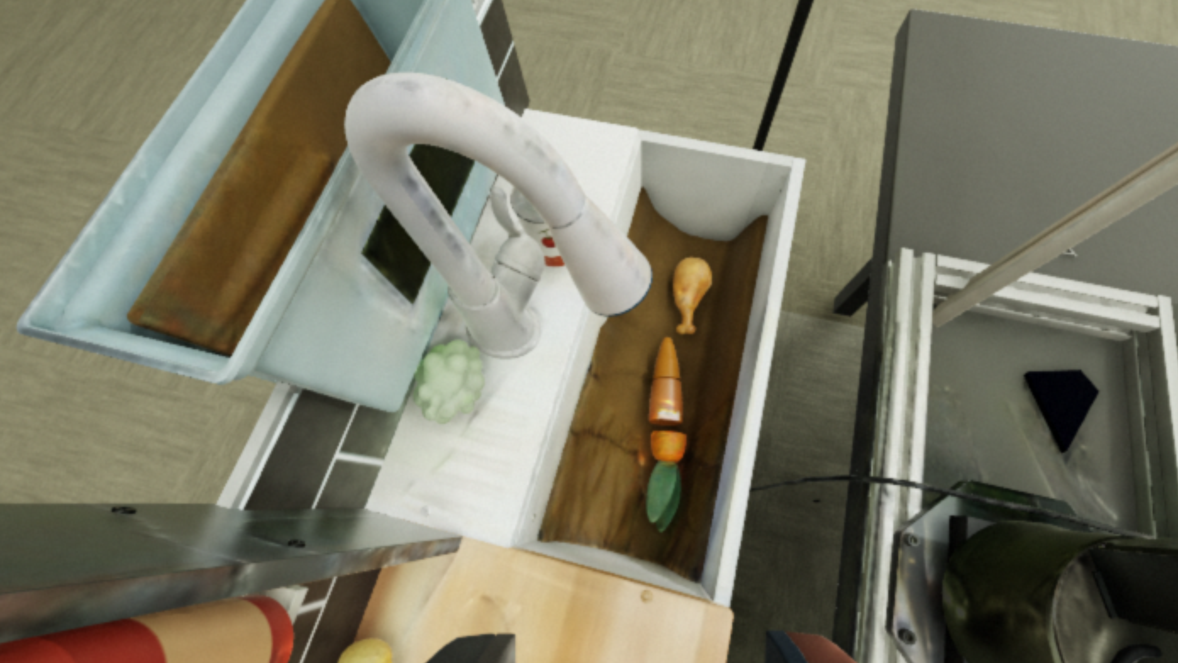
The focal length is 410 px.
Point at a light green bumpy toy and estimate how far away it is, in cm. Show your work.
Position in the image: (460, 372)
Edges: (449, 342), (449, 422)
Span in pixels = 422 - 342 = 80 px
Actual span ≈ 5.6 cm
Depth = focal length × actual span / span in pixels = 410 × 5.6 / 80 = 28.7 cm
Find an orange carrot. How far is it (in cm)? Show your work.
Position in the image: (666, 502)
Edges: (660, 532), (669, 431)
Span in pixels = √((669 - 660)² + (532 - 431)²) = 101 px
Actual span ≈ 9.6 cm
Depth = focal length × actual span / span in pixels = 410 × 9.6 / 101 = 39.0 cm
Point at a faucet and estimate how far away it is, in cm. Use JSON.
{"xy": [465, 131], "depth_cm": 12.8}
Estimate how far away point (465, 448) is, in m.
0.306
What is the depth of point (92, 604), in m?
0.102
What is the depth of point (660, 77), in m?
1.147
